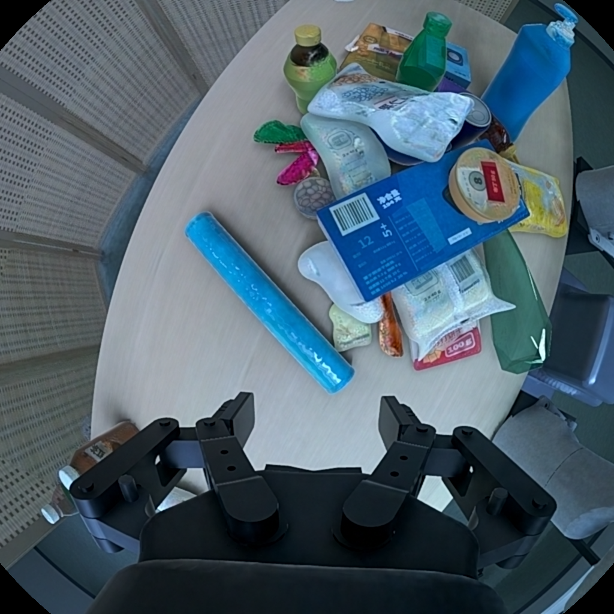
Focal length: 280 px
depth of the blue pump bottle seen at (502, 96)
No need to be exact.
26 cm.
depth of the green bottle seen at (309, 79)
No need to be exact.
25 cm.
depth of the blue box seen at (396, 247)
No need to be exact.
25 cm.
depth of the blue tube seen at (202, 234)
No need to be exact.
33 cm.
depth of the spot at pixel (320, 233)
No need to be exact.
36 cm.
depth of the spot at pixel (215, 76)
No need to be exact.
91 cm.
